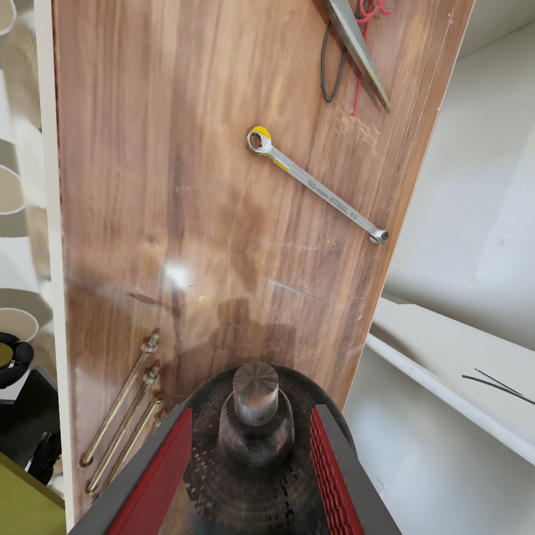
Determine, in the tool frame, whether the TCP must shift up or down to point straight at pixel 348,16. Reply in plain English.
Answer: For pointing at pixel 348,16, the required vertical shift in the gripper's frame is up.
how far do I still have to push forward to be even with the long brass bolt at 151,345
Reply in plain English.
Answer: The gripper's remaining advance to be level with the long brass bolt at 151,345 is 5.2 cm.
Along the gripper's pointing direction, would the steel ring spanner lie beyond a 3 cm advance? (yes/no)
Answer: yes
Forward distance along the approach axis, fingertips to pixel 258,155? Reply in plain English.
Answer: Looking down the gripper's axis, the fingertips are behind pixel 258,155 by 4.3 cm.
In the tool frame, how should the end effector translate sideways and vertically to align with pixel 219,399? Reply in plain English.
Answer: The alignment correction needed for pixel 219,399 in gripper coordinates is 3.0 cm left and 2.5 cm down.
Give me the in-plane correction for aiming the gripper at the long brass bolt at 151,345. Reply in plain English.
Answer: For the TCP to aim directly at the long brass bolt at 151,345, the required in-plane correction is 7.8 cm left and 2.0 cm up.
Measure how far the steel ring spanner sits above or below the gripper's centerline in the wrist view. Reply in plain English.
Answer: In the gripper frame, the steel ring spanner's up/down displacement from the approach line is 16.1 cm up.
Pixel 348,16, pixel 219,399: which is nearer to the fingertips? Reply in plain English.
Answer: Considering pixel 348,16 and pixel 219,399, the one nearest the gripper tips turns out to be pixel 219,399.
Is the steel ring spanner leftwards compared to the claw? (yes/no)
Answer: no
